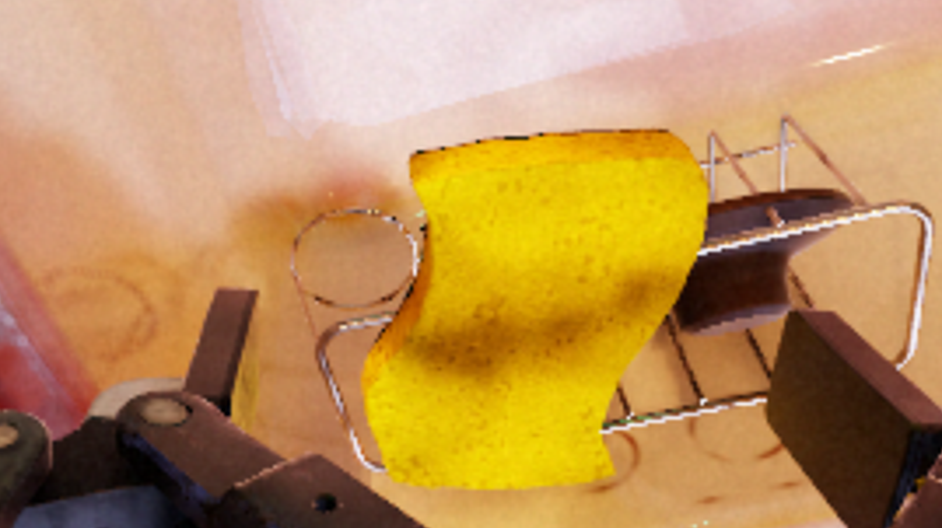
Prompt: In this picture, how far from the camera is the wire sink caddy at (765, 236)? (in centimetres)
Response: 25.9 centimeters

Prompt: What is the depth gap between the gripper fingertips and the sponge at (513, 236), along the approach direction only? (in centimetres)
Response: 6.5 centimeters

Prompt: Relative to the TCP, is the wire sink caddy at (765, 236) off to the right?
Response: yes

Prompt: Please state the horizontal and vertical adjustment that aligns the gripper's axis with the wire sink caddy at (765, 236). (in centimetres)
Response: right: 8.6 centimeters, down: 1.6 centimeters

